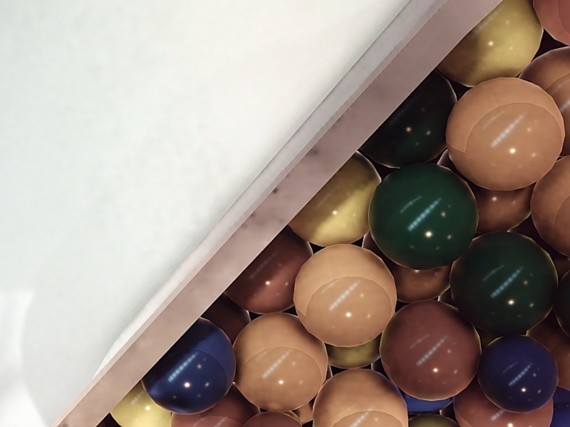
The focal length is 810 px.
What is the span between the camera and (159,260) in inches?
6.42

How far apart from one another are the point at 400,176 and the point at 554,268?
0.030 m

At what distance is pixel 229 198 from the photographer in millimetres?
158

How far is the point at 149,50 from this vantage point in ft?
0.470

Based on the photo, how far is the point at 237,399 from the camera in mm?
148

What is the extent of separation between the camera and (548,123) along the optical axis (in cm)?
12.0

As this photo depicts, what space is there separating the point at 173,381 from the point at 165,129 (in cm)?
4.7

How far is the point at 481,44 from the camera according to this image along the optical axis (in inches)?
4.86

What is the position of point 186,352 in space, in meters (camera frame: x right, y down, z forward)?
(-0.016, 0.022, 0.131)

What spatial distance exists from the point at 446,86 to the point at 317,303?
4.1 centimetres

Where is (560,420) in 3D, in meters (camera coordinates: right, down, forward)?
(0.051, 0.038, 0.154)

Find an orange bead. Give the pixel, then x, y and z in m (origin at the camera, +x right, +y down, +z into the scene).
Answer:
[490, 153], at (0.030, -0.009, 0.121)

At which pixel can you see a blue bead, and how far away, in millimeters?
(532, 379), 132 millimeters

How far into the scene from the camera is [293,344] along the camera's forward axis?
13.9 centimetres

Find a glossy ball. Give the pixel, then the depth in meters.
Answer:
(416, 354), 0.137 meters

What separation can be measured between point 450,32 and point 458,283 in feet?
0.182

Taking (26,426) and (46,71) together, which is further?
(26,426)

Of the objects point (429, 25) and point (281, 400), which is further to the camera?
point (281, 400)

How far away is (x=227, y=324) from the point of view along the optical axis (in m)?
0.148

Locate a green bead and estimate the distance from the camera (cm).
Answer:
[520, 290], 13.1 cm

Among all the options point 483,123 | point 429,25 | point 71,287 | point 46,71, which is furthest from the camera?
point 71,287
